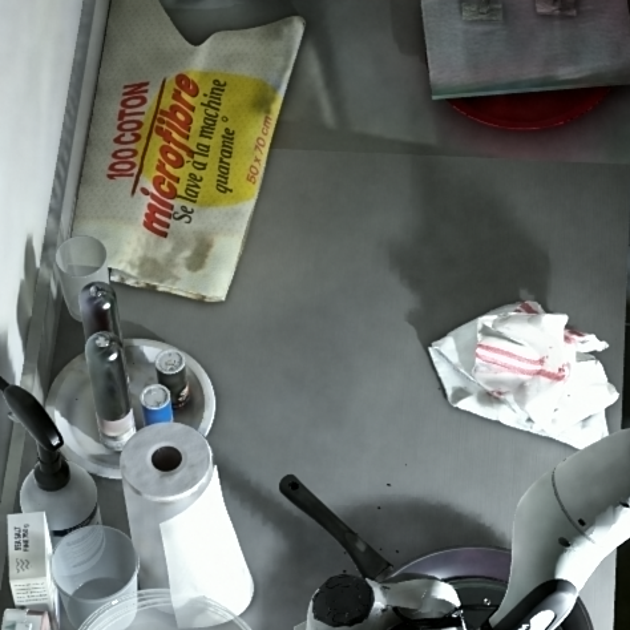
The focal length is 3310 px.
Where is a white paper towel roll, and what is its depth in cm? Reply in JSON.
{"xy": [177, 469], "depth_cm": 411.0}
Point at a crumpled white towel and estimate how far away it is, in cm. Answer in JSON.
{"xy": [536, 347], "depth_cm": 447.3}
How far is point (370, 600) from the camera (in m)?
3.680
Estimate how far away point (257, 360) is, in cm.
454.6
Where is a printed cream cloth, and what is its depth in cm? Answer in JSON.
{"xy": [140, 156], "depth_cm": 471.7}
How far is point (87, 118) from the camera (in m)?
4.756
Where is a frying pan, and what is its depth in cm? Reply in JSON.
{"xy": [439, 558], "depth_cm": 430.6}
